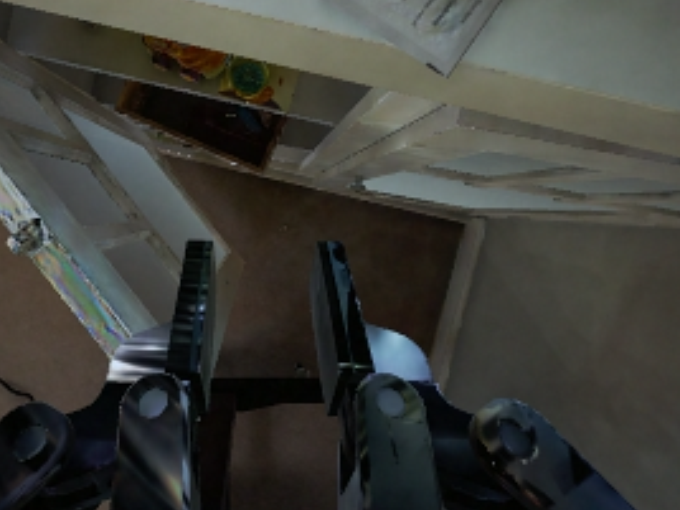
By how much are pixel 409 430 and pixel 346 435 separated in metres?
0.017

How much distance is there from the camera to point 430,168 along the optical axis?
573mm

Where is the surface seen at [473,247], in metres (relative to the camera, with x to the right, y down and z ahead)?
(0.362, -0.037, 1.314)

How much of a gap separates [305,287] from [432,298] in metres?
0.401

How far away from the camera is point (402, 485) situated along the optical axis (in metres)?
0.068

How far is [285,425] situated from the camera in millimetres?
1348

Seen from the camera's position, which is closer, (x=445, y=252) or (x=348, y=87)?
(x=348, y=87)

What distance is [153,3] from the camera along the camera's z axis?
0.578ft

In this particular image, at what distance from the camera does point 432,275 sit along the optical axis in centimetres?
137.5

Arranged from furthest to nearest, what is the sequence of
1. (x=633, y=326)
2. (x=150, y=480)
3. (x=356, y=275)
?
(x=356, y=275) > (x=633, y=326) > (x=150, y=480)

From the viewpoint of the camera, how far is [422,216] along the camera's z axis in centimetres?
134.3

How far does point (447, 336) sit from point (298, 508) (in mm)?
742

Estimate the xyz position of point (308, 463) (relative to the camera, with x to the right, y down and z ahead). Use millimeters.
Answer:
(-133, 662, 1380)

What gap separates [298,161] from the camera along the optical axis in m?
1.149

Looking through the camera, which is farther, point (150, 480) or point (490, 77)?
point (490, 77)

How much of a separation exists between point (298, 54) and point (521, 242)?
3.361 ft

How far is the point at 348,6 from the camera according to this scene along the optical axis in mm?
184

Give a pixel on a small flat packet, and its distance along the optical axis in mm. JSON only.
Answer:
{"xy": [447, 1], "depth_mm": 188}
